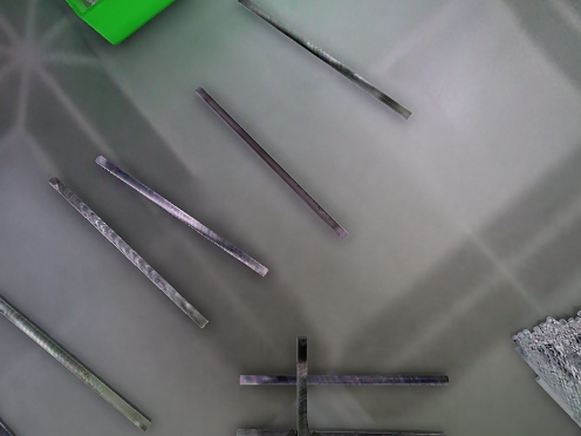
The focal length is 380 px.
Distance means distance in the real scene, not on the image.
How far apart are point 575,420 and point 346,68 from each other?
0.750 feet

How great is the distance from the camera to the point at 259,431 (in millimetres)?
206

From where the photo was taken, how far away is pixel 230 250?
207mm

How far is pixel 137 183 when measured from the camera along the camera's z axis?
211 millimetres

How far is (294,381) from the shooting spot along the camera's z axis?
0.670ft

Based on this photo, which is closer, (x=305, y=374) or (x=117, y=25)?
(x=305, y=374)

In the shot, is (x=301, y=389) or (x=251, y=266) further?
(x=251, y=266)

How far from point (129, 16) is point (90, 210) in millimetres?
106

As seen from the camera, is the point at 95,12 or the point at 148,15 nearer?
the point at 95,12

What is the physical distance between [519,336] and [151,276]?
0.20m

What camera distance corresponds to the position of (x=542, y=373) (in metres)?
0.20

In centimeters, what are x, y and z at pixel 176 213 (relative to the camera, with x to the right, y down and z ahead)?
(-6.2, -0.2, 20.9)

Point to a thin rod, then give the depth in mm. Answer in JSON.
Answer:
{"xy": [303, 421], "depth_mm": 178}

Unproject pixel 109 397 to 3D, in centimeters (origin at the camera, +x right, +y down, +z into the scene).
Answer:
(-9.6, 9.6, 20.9)

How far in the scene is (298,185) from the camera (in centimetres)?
20.7

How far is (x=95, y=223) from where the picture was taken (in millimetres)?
211

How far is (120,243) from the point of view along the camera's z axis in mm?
211
